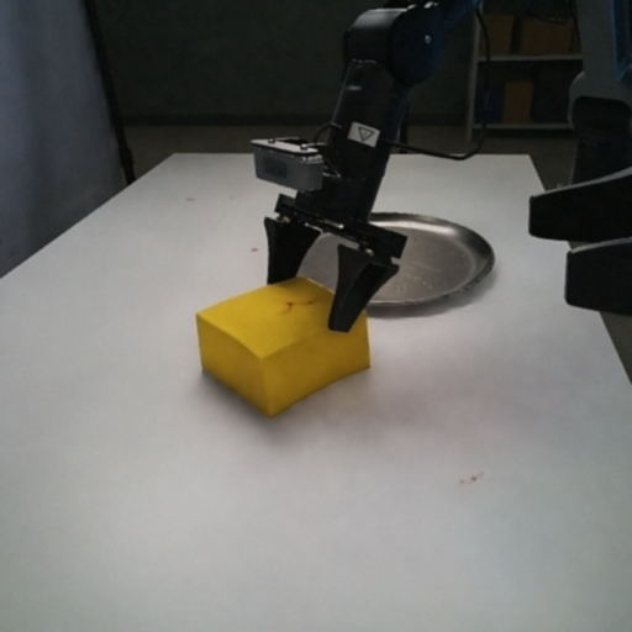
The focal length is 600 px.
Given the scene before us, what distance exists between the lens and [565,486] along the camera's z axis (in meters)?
0.420

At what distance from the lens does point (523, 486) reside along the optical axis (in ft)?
1.382

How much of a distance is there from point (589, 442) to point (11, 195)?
1.109 meters

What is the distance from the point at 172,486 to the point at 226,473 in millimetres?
40

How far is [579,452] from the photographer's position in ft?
1.470

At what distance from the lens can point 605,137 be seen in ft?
2.537

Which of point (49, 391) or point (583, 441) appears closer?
point (583, 441)

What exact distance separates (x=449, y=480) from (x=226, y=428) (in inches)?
7.08

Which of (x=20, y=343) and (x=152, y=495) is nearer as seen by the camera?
(x=152, y=495)

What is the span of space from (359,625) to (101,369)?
346 mm

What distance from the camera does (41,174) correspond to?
1.234 m

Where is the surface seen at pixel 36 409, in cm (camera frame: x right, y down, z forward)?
(-24.2, 8.1, 52.0)

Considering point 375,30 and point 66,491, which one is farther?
point 375,30

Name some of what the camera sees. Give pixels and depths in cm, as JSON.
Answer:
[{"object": "yellow sponge", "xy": [270, 352], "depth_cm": 46.9}]

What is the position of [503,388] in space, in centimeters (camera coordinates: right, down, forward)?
(16.1, 6.2, 51.9)

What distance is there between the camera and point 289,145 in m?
0.474

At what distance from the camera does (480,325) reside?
609 mm

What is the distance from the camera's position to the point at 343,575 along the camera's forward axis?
366mm
